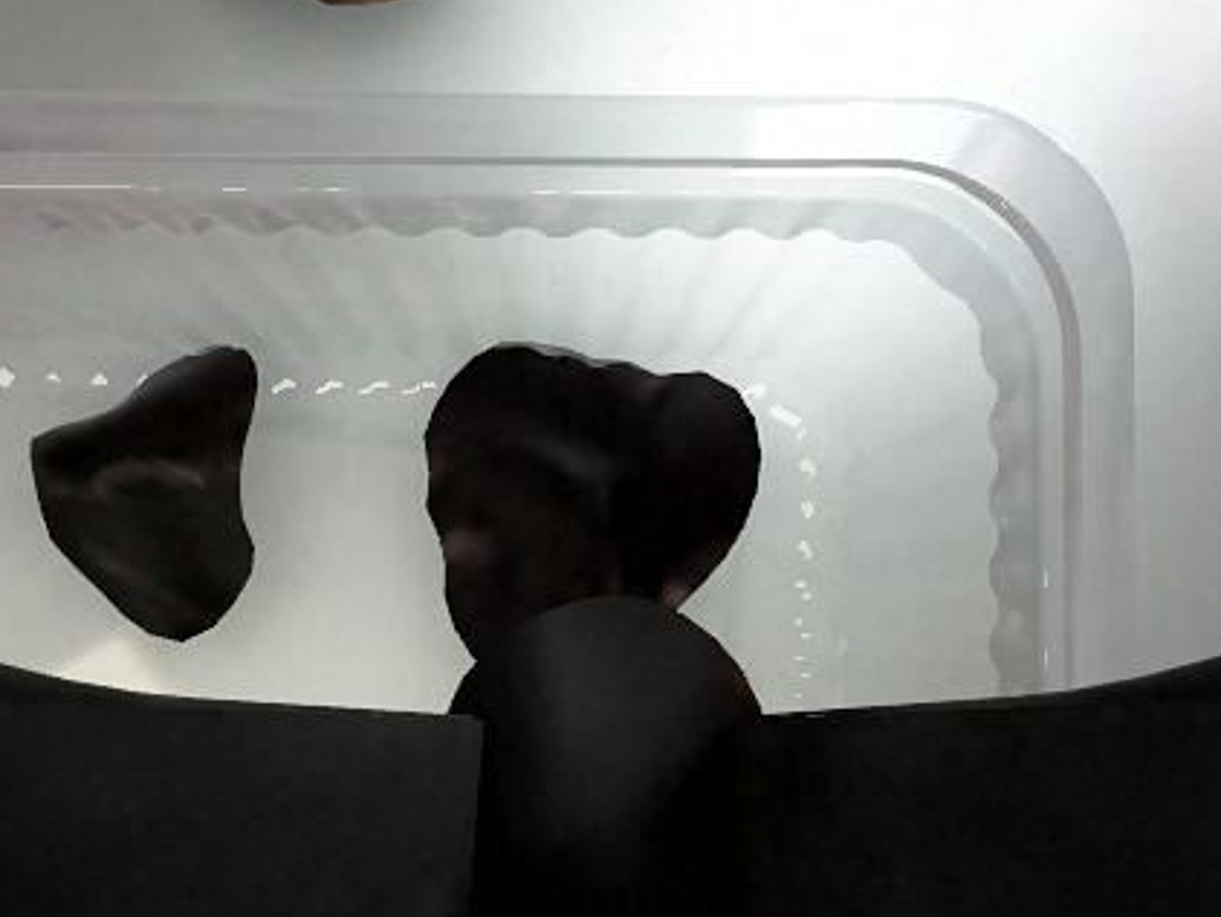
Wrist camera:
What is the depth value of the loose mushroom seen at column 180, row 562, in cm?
9.8 cm

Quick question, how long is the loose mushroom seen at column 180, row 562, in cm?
3.4 cm

